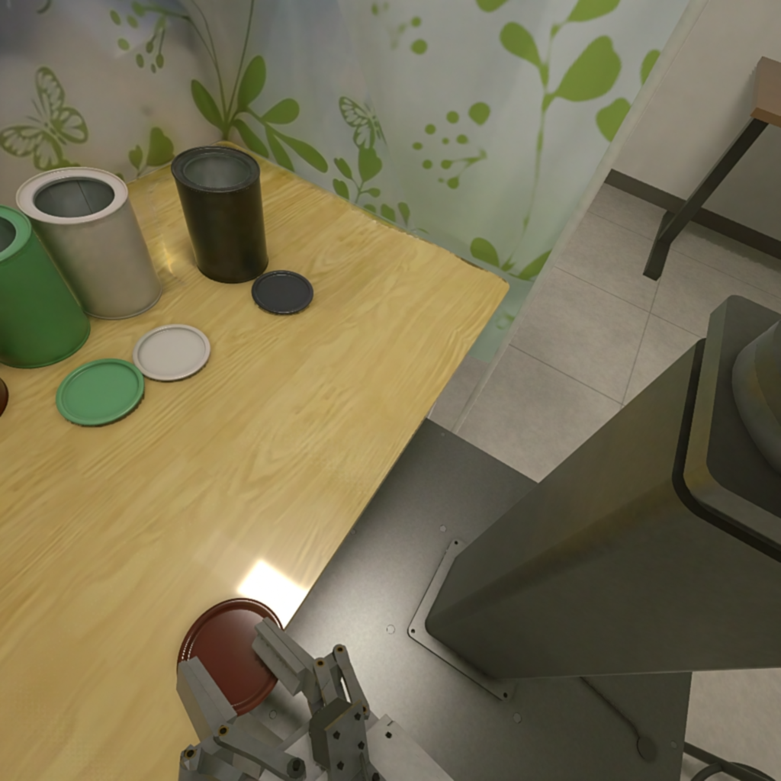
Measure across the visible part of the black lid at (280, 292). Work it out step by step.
Actual span ≈ 8.6 cm
Edges: (251, 292), (313, 292)
Span in the image = 313 - 251 = 62 px
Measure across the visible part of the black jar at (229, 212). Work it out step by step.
Actual span ≈ 10.0 cm
Edges: (186, 224), (262, 203)
Span in the image = sqrt((262 - 186)^2 + (224 - 203)^2) = 79 px
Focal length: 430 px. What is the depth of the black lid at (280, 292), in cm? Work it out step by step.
Depth = focal length * actual span / span in the image = 430 * 8.6 / 62 = 59.6 cm
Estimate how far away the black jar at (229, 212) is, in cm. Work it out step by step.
Depth = focal length * actual span / span in the image = 430 * 10.0 / 79 = 54.4 cm
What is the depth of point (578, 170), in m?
0.53
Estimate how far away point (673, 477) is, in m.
0.22
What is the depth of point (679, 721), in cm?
66.5
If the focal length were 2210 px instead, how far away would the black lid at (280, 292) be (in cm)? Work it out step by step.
Depth = focal length * actual span / span in the image = 2210 * 8.6 / 62 = 306.5 cm
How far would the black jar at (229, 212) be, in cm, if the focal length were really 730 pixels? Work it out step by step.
Depth = focal length * actual span / span in the image = 730 * 10.0 / 79 = 92.4 cm
